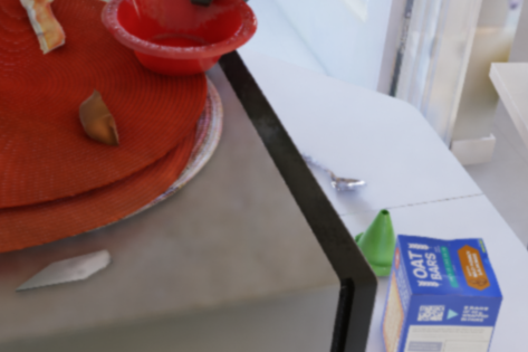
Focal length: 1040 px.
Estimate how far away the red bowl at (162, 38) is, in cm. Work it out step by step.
Actual size ≈ 14.2 cm
Edge pixels: (107, 28), (256, 28)
Size in pixels = 256 - 107 = 149 px
Depth = focal length · actual size / size in pixels = 1040 · 14.2 / 149 = 99.1 cm
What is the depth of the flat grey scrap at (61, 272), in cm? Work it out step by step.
Actual size ≈ 6.7 cm
Edge pixels: (25, 282), (112, 260)
Size in pixels = √((112 - 25)² + (282 - 260)²) = 90 px
Depth = focal length · actual size / size in pixels = 1040 · 6.7 / 90 = 77.4 cm
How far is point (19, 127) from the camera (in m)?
0.912
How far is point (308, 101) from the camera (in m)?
1.567
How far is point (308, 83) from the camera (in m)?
1.611
